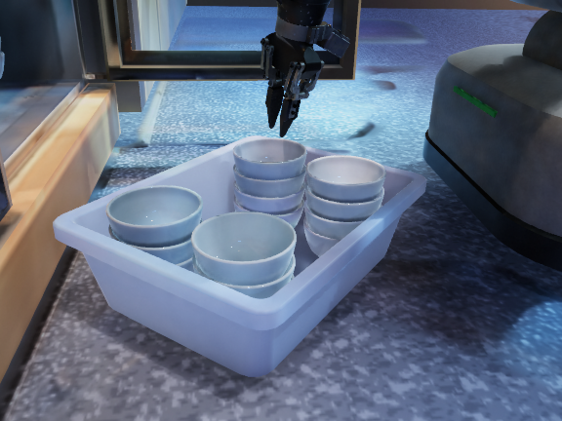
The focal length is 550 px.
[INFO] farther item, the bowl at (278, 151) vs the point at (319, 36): The bowl at (278, 151)
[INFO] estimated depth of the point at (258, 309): 49.6 cm
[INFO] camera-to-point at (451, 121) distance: 95.1 cm
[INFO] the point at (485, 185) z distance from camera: 83.0 cm
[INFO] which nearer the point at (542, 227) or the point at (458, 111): The point at (542, 227)
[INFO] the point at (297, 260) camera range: 81.1 cm
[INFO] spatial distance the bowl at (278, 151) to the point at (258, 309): 43.1 cm
